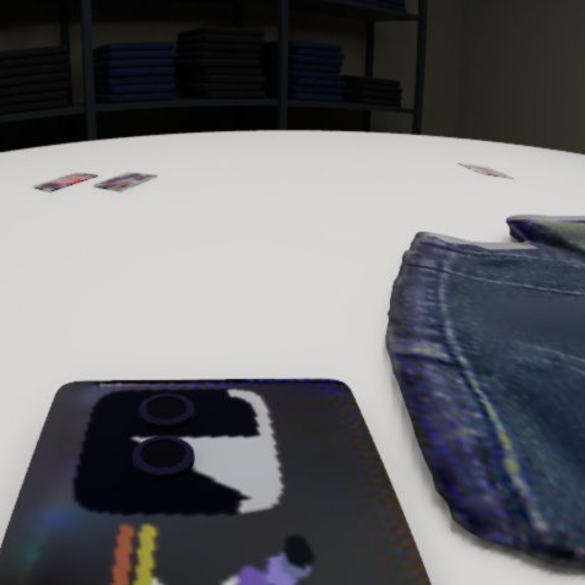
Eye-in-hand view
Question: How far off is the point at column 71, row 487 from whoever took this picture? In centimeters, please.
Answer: approx. 9.6 centimetres

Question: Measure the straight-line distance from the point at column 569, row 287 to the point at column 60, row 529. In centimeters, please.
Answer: approx. 24.5 centimetres

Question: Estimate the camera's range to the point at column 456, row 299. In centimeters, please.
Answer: approx. 22.7 centimetres

